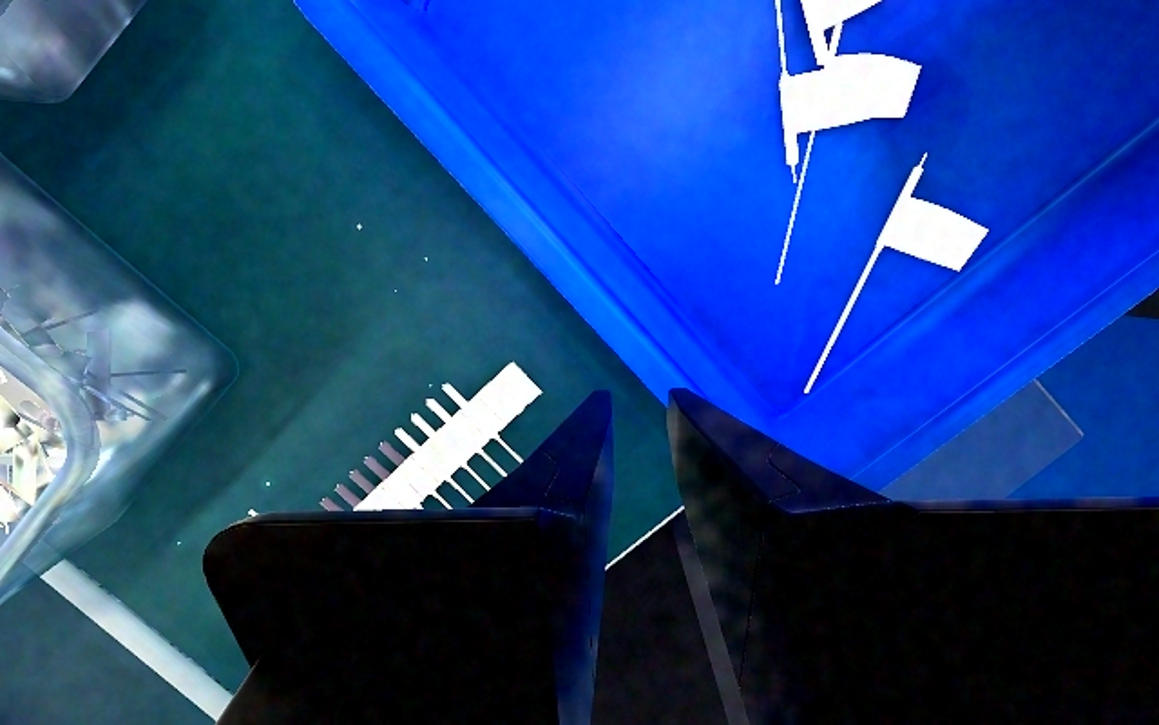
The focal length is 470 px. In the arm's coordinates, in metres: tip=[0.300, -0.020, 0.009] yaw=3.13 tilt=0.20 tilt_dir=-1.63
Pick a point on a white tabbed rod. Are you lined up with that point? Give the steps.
White tabbed rod: at (957, 240)
Going straight down, the gripper lands at: (623, 359)
Error right in the image ≈ 0.108 m
Error up in the image ≈ 0.037 m
Image right, in the arm's axes = (cos(yaw), sin(yaw)) = (cos(3.13), sin(3.13)) = (-1.000, 0.012)
Image up, in the arm's axes = (-sin(yaw), cos(yaw)) = (-0.012, -1.000)
Move = error right · image right + error up · image up = 0.108 · (-1.000, 0.012) + 0.037 · (-0.012, -1.000) = (-0.108, -0.036) m
Goal = tip + move = (0.300, -0.020) + (-0.108, -0.036) = (0.192, -0.056) m
Length of the move = √((-0.108)² + (-0.036)²) = 0.114 m
Lined up (within 0.02 m)? 0.114 ≥ 0.02, so no
